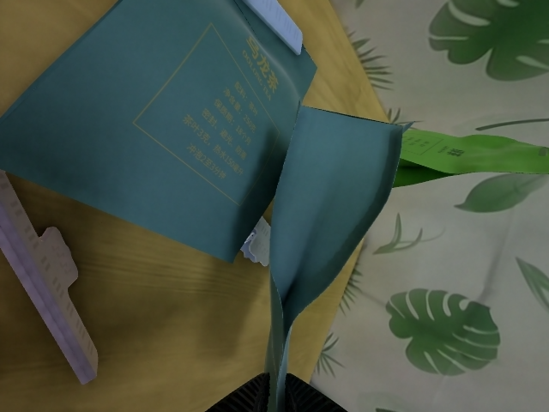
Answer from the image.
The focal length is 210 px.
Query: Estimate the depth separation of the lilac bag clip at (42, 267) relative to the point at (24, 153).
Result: by 4.0 centimetres
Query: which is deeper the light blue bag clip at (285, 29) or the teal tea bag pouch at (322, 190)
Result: The light blue bag clip is the farther one.
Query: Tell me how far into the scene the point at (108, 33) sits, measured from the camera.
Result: I'd estimate 8.4 centimetres.
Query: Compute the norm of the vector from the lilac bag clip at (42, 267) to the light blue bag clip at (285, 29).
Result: It's about 25.5 centimetres.
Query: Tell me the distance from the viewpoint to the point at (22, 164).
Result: Somewhere near 7.9 centimetres.
